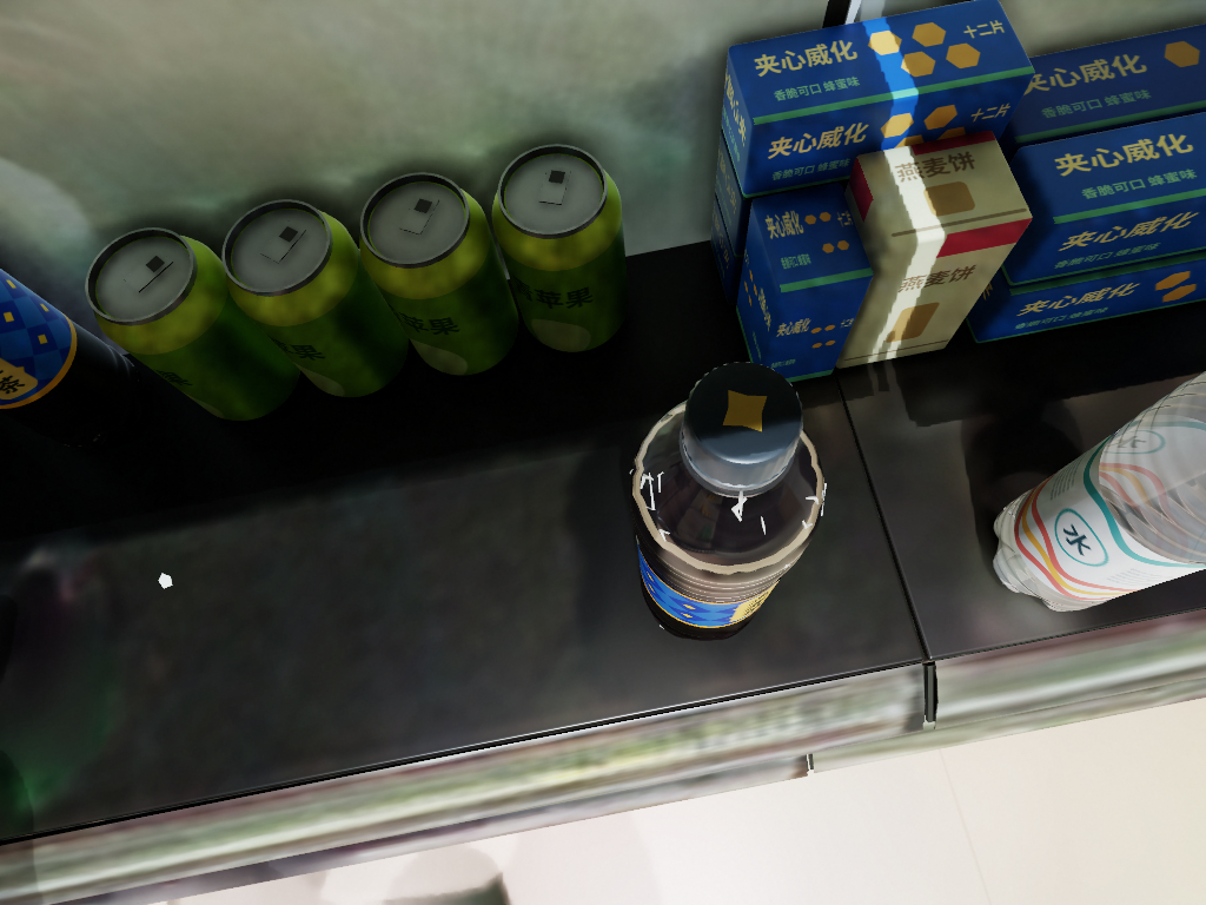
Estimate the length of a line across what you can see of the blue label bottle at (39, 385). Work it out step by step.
Physical size ≈ 6.0 cm
Opposite edges: (15, 420), (81, 327)
Size in pixels = √((81 − 15)² + (420 − 327)²) = 114 px
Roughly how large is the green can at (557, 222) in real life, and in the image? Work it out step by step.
Physical size ≈ 11.7 cm
Opposite edges: (551, 145), (568, 352)
Size in pixels = √((568 − 551)² + (352 − 145)²) = 208 px
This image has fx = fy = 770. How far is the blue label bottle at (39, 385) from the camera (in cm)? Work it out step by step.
Distance = focal length × physical size / size in pixels = 770 × 6.0 / 114 = 40.5 cm
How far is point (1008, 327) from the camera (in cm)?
44.2
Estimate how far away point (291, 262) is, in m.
0.376
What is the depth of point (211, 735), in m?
0.409
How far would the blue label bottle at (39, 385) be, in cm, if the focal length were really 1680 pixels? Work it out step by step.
Distance = focal length × physical size / size in pixels = 1680 × 6.0 / 114 = 88.4 cm
